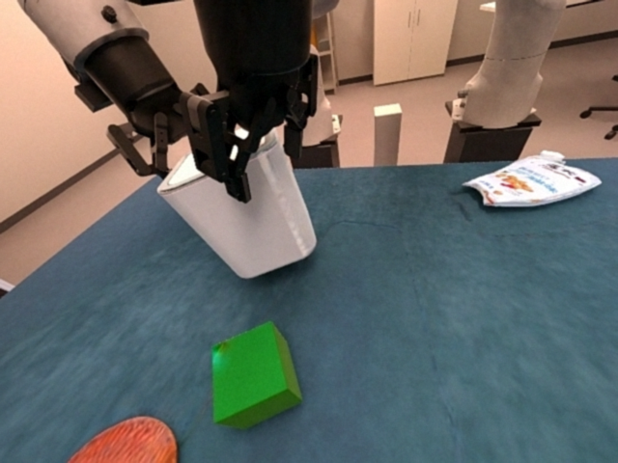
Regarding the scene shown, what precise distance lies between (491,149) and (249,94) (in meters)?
0.697

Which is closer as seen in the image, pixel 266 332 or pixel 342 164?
pixel 266 332

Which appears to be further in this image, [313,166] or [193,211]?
[313,166]

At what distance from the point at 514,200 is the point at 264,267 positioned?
1.358ft

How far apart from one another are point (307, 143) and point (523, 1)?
518 millimetres

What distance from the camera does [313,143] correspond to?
0.695 m

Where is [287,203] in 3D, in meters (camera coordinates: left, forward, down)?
(0.025, 0.264, -0.033)

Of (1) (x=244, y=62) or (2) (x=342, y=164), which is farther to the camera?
(2) (x=342, y=164)

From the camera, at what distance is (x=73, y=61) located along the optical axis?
0.230 m

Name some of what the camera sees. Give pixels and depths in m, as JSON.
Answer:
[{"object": "white bin", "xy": [270, 247], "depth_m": 0.298}, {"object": "white snack bag", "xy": [547, 186], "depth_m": 0.374}]

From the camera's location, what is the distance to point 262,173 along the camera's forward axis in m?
0.233

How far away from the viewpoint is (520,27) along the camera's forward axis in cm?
45.0

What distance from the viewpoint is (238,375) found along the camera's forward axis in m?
0.224

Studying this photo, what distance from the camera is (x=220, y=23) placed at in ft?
0.421

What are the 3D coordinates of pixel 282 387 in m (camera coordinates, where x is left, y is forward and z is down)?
(0.025, 0.210, 0.144)

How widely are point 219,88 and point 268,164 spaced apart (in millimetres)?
82

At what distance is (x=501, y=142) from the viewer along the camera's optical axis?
1.920 ft

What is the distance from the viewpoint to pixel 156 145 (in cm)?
27.5
